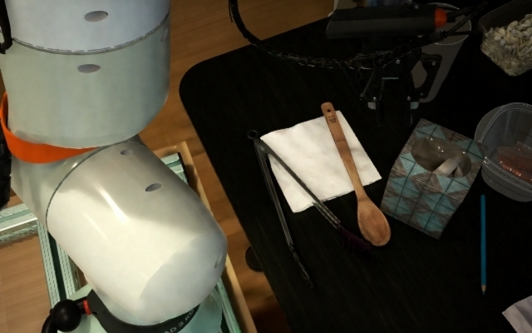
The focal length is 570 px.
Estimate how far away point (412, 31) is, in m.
0.689
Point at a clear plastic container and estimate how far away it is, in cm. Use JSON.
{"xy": [490, 51], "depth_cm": 111.5}
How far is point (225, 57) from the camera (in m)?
1.164
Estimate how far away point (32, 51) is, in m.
0.322
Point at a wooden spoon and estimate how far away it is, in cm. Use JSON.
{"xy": [366, 213], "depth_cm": 95.0}
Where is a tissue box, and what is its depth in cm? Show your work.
Position in the image: (407, 192)
Endpoints: (408, 224), (453, 131)
Size in pixels = sqrt((453 - 408)^2 + (224 - 131)^2) = 103 px
True size ≈ 16.8 cm
Depth = focal length * true size / size in pixels = 570 * 16.8 / 103 = 93.0 cm
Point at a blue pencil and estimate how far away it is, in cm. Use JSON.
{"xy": [481, 206], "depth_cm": 95.5}
